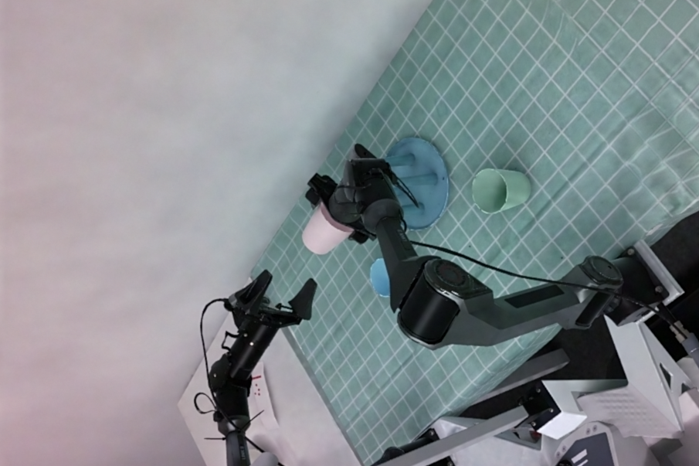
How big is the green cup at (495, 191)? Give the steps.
Physical size ≈ 10.1 cm
Endpoints: (472, 191), (530, 191)
Apparent size = 530 − 472 = 58 px
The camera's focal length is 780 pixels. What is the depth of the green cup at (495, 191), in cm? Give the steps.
Distance from the camera = focal length × physical size ÷ apparent size = 780 × 10.1 ÷ 58 = 135.8 cm
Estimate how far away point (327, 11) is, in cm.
134.9
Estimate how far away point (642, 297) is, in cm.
114.0
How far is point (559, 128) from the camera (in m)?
1.30
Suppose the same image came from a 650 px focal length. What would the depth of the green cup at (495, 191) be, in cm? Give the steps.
Distance from the camera = focal length × physical size ÷ apparent size = 650 × 10.1 ÷ 58 = 113.2 cm
